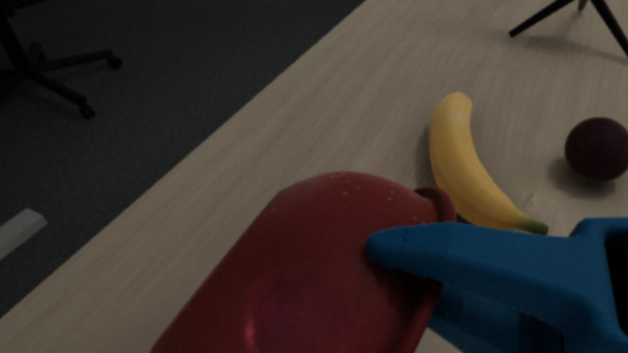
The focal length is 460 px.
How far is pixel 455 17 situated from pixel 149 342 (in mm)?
546

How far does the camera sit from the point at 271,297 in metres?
0.140

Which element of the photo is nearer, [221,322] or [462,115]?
[221,322]

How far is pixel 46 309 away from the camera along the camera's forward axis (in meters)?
0.343

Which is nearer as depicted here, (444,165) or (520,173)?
(444,165)

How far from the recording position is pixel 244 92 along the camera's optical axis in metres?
1.867

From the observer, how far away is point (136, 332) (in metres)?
0.324

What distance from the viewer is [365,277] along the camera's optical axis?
140mm

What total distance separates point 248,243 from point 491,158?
12.45 inches

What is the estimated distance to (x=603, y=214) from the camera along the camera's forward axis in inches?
14.03

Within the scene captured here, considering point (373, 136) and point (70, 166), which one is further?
point (70, 166)

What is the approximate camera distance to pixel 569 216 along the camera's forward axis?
0.358m

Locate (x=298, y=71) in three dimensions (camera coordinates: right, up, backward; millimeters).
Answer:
(-17, 126, -547)

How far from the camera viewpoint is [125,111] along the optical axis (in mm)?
1829

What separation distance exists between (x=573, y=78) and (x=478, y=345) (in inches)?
18.00

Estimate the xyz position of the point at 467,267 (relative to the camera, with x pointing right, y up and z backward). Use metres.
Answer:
(0.042, -0.025, -0.125)

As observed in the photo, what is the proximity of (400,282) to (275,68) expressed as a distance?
1.921m
